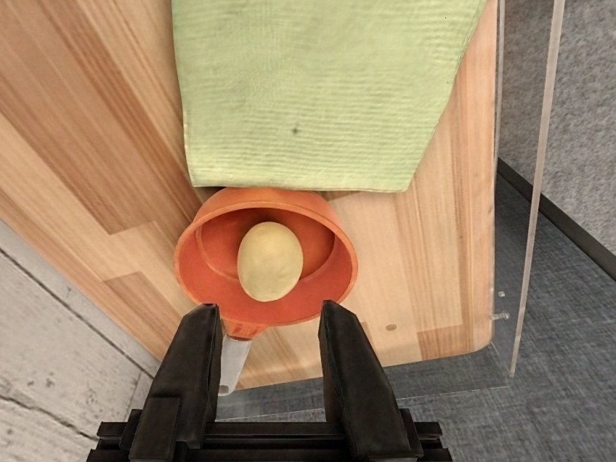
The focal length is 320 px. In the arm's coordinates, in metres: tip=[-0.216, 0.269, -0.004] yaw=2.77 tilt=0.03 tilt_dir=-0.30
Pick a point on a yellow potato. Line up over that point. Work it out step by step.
Yellow potato: pixel (260, 254)
Going straight down, the gripper lands at: (272, 277)
Offset right in the picture ~ -0.006 m
Offset up in the picture ~ 0.010 m
Picture right, in the arm's axes = (cos(yaw), sin(yaw)) = (cos(2.77), sin(2.77)) = (-0.932, 0.363)
Picture up, in the arm's axes = (-sin(yaw), cos(yaw)) = (-0.363, -0.932)
Move = offset right * picture right + offset up * picture up = -0.006 * (-0.932, 0.363) + 0.010 * (-0.363, -0.932) = (0.002, -0.011) m
New position = tip + move = (-0.216, 0.269) + (0.002, -0.011) = (-0.214, 0.258) m
Distance to move = sqrt(0.002**2 + (-0.011)**2) = 0.011 m
Lined up already (within 0.02 m)? 0.011 < 0.02, so yes
